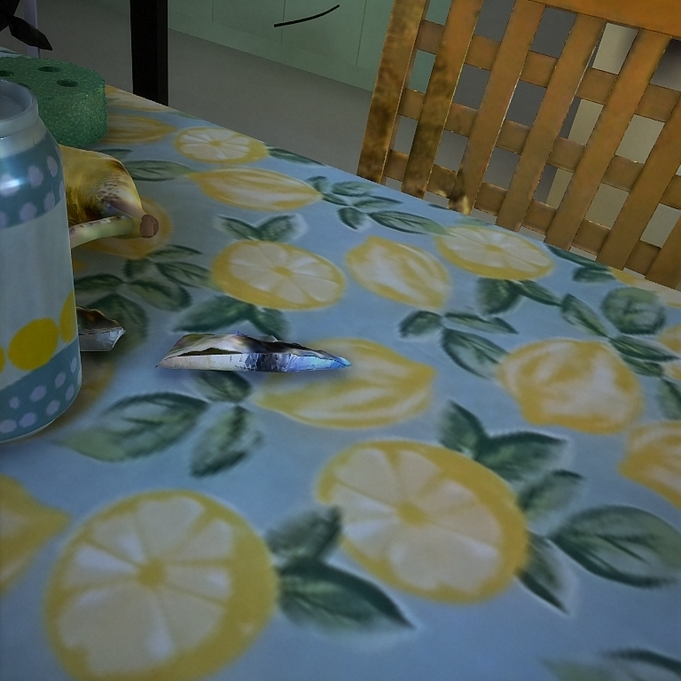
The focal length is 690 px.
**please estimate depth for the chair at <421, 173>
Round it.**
About 74 cm from the camera.

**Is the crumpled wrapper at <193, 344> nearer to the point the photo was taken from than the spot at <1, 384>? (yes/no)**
No.

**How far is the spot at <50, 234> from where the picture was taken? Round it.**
It's roughly 22 cm from the lens.

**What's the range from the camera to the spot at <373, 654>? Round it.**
Around 21 cm.

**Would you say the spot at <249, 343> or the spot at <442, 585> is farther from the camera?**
It's the spot at <249, 343>.

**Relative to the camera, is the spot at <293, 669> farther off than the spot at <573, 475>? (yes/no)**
No.

